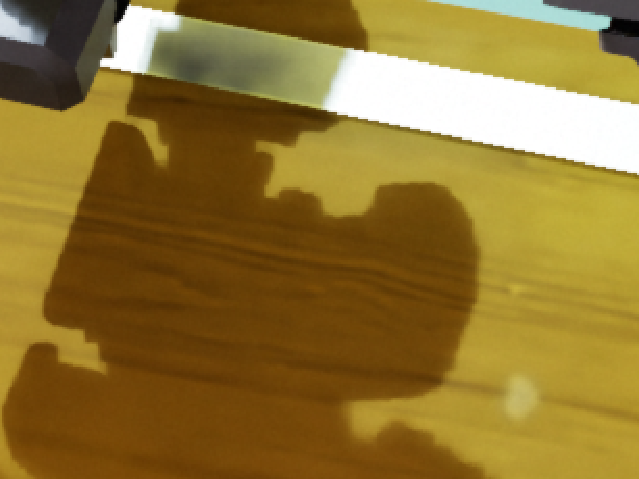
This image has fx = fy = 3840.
The vector from the point at (x=334, y=55) to the ruler at (x=171, y=53) has a length of 0.06 m.
The ruler at (x=171, y=53) is at a depth of 1.34 m.
The point at (x=327, y=44) appears at a camera distance of 1.33 m.
Along the camera's viewing axis, the point at (x=567, y=3) is 0.89 m out.
Along the camera's viewing axis, the point at (x=450, y=69) is 1.32 m out.
The camera is separated from the point at (x=612, y=121) by 1.30 m.
By my estimate, the point at (x=334, y=55) is 1.33 m from the camera.
The scene depth at the point at (x=42, y=7) is 1.20 m.
